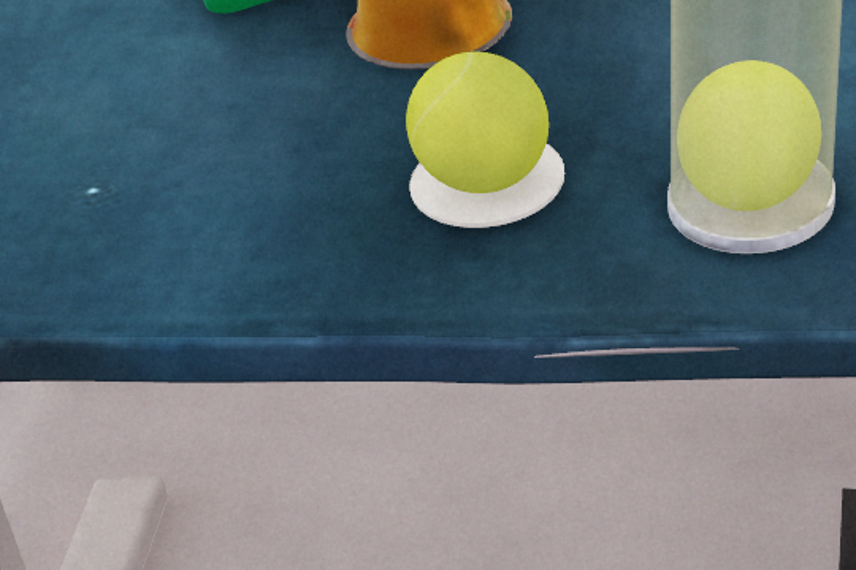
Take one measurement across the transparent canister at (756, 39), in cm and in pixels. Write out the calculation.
Actual span ≈ 7.0 cm
Edges: (670, 38), (840, 40)
Apparent span = √((840 − 670)² + (40 − 38)²) = 170 px
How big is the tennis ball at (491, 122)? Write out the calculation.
Actual span ≈ 6.4 cm
Edges: (406, 122), (548, 122)
Apparent span = 548 − 406 = 142 px
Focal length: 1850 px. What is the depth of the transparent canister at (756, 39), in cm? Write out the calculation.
Depth = focal length × actual span / apparent span = 1850 × 7.0 / 170 = 76.2 cm
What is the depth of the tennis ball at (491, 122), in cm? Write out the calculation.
Depth = focal length × actual span / apparent span = 1850 × 6.4 / 142 = 83.4 cm
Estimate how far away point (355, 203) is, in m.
0.86
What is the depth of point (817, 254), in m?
0.79
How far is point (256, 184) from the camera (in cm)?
88.0
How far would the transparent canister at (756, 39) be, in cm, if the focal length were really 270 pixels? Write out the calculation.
Depth = focal length × actual span / apparent span = 270 × 7.0 / 170 = 11.1 cm
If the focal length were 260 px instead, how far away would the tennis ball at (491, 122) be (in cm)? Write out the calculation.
Depth = focal length × actual span / apparent span = 260 × 6.4 / 142 = 11.7 cm
